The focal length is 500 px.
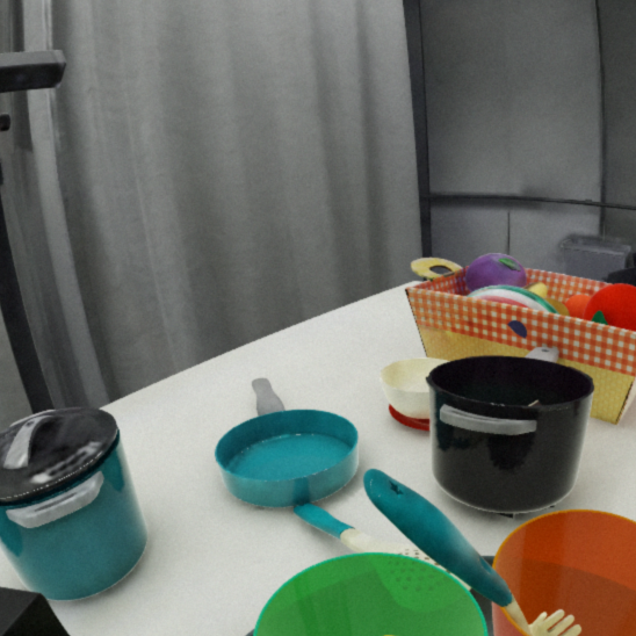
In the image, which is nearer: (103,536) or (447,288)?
(103,536)

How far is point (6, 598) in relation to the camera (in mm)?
47

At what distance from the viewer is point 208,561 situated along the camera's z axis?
11.34 inches

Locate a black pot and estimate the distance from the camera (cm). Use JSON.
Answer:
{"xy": [499, 455], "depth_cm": 27.2}

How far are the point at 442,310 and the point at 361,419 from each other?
0.141m

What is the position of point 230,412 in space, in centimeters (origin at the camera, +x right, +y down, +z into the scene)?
(-9.1, 9.5, 49.7)

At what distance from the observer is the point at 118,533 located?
0.886 feet

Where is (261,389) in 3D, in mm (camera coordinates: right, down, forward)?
(-56, 69, 483)

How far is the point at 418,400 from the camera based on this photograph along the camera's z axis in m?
0.409

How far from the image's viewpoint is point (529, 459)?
0.267 m

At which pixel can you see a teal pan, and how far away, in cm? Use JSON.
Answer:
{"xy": [306, 455], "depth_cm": 39.8}

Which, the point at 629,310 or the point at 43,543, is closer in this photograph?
the point at 43,543

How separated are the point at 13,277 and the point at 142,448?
0.758ft

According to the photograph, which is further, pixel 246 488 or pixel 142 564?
pixel 246 488

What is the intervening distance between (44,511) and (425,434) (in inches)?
12.26

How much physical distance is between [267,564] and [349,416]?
20.3cm

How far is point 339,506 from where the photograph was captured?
0.332 meters

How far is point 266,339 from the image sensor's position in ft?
2.353

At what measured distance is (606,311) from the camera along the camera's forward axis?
0.417 metres
